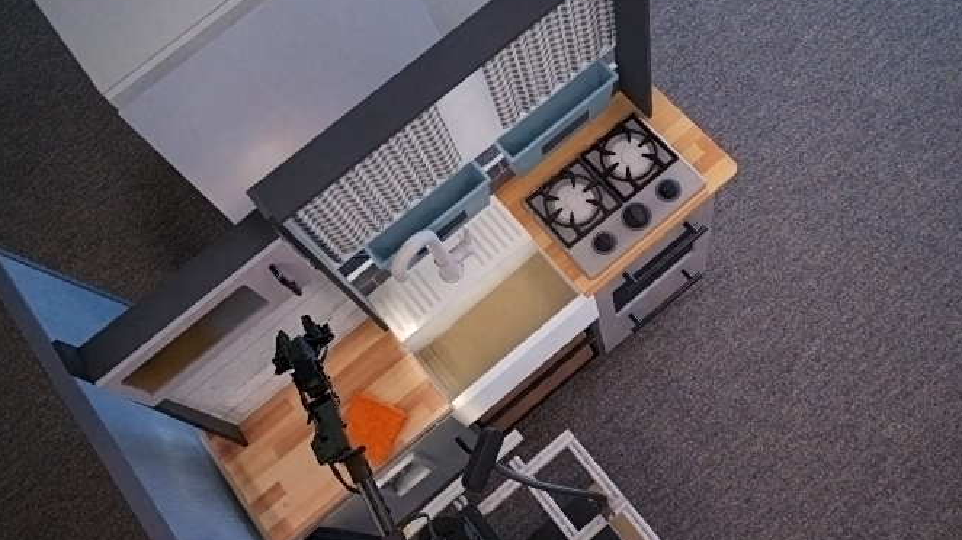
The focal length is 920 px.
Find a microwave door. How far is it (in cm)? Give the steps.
Pixel: (151, 365)
Edges: (123, 397), (302, 257)
Size in the image = sqrt((302 - 123)^2 + (397 - 257)^2) = 227 px
True size ≈ 32.4 cm
Distance = focal length * true size / size in the image = 920 * 32.4 / 227 = 131.3 cm
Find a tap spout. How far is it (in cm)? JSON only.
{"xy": [400, 267], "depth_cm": 157.3}
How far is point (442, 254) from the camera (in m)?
1.668
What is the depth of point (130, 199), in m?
2.590
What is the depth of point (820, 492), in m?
2.028
